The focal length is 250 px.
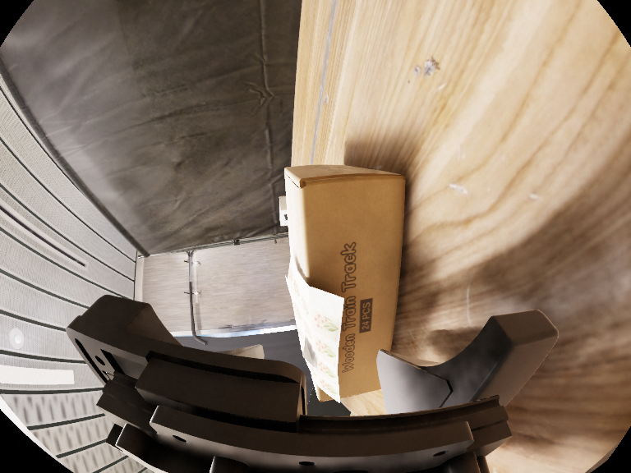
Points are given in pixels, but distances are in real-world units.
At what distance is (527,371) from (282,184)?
40.78 inches

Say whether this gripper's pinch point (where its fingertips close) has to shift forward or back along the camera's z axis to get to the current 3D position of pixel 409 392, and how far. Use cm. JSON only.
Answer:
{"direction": "back", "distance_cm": 6.1}

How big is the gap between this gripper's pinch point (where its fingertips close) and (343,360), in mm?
55

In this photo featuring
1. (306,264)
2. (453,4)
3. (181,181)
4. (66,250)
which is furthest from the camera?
(66,250)

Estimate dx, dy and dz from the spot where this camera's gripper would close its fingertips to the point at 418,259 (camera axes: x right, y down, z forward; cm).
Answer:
(6.3, -6.0, 0.4)

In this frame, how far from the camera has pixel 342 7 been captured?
0.637 ft

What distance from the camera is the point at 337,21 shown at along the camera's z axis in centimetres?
21.7

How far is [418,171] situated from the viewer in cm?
14.1

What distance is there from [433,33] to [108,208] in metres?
1.19

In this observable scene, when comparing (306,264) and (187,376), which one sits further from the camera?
(306,264)

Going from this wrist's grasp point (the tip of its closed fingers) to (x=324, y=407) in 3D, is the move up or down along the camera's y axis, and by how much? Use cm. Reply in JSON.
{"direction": "down", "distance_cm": 106.2}

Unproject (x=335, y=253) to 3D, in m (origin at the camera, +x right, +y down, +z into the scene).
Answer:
(0.013, 0.011, 0.161)

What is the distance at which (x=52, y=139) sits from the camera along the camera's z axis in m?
0.46

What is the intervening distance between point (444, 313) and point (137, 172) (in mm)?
976

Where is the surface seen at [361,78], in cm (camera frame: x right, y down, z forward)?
(4.1, -14.2, 19.5)

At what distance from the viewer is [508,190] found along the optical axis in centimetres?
7.8

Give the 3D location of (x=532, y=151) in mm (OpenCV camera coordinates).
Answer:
(76, -30, 63)

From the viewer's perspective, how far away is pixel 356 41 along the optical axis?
186 millimetres

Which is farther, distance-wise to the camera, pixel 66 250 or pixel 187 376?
pixel 66 250

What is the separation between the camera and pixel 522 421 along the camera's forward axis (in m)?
0.06

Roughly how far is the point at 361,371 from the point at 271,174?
0.86 metres

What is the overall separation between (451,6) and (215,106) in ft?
2.18

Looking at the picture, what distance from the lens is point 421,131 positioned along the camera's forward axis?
0.13m

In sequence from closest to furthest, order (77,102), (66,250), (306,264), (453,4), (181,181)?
1. (453,4)
2. (306,264)
3. (77,102)
4. (181,181)
5. (66,250)

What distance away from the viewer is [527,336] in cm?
4.0

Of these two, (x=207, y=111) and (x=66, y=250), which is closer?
(x=207, y=111)

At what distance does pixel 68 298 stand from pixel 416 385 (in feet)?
6.45
